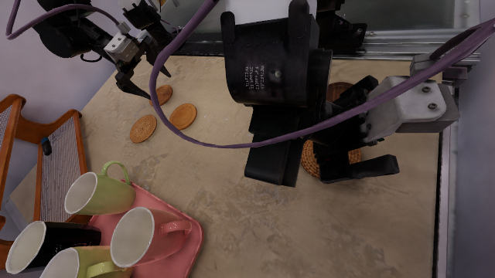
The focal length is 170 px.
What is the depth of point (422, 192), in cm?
26.7
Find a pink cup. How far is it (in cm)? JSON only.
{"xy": [145, 225], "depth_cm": 33.0}
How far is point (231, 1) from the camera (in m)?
0.124
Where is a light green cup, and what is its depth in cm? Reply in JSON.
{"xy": [104, 201], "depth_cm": 35.5}
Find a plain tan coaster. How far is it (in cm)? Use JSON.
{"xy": [186, 115], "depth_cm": 50.4}
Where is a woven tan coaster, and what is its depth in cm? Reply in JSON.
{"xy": [139, 136], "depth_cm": 52.7}
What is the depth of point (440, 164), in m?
0.289
